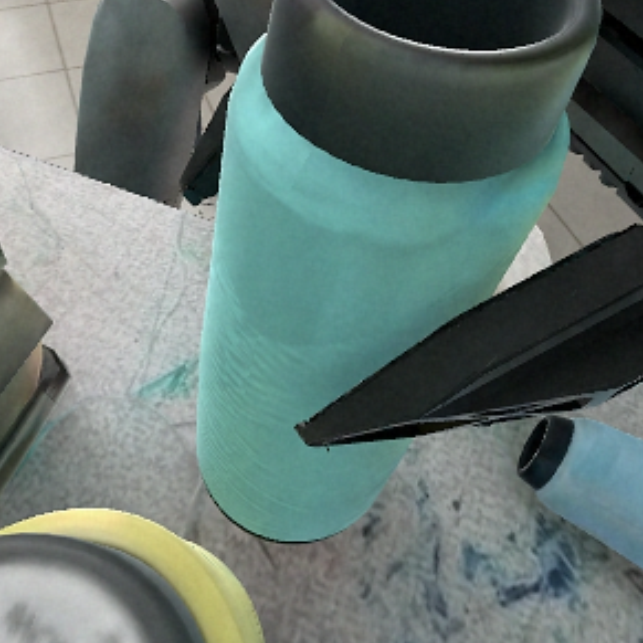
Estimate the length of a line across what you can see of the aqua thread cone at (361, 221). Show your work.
Real size ≈ 4.2 cm
Endpoints: (221, 165), (502, 278)
Apparent size = √((502 - 221)² + (278 - 165)²) = 303 px
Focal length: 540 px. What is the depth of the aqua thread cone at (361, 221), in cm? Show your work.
Distance = focal length × real size / apparent size = 540 × 4.2 / 303 = 7.5 cm
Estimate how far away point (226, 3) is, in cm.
37.3
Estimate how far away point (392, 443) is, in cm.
11.7
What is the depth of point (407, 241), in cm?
6.3
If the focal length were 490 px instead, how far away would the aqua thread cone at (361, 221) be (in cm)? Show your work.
Distance = focal length × real size / apparent size = 490 × 4.2 / 303 = 6.8 cm
